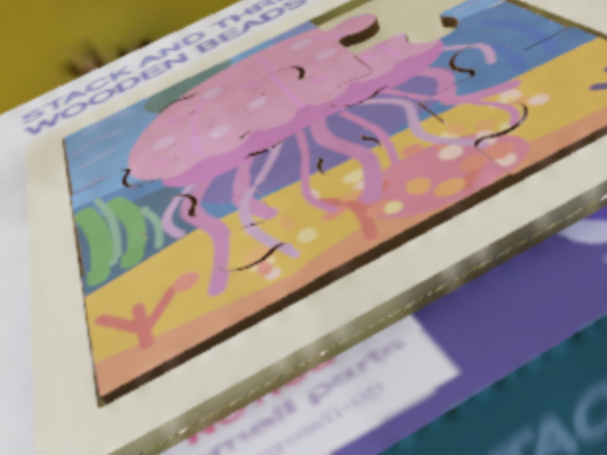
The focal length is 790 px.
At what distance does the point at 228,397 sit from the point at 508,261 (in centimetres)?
3.7

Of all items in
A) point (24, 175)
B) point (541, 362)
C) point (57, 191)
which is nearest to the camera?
point (541, 362)

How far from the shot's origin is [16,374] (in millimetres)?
116

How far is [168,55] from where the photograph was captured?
8.11 inches

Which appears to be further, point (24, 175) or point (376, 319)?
point (24, 175)

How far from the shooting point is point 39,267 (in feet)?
0.43

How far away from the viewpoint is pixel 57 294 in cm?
12.2

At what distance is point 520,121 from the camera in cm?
11.3

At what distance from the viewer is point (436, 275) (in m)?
0.09

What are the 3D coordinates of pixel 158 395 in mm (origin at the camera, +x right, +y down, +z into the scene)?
(-17, 20, 95)

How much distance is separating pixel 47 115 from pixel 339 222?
0.12 meters

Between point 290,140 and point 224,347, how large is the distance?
0.05m

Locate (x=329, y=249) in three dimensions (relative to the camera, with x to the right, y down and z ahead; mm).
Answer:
(4, 3, 105)

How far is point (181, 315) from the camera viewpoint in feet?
0.35

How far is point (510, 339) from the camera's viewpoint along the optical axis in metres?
0.09

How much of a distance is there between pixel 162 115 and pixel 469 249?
0.291 feet

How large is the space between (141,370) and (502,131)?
6.0 cm

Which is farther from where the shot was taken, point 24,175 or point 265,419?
point 24,175

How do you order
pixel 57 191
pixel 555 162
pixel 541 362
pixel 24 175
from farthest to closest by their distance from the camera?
pixel 24 175, pixel 57 191, pixel 555 162, pixel 541 362

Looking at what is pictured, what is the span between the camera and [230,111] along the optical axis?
15.3 centimetres

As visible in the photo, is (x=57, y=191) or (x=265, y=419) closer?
(x=265, y=419)

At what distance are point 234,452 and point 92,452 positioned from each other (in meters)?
0.02

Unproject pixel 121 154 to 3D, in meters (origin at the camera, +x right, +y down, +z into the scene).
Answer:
(-0.035, -0.014, 0.155)
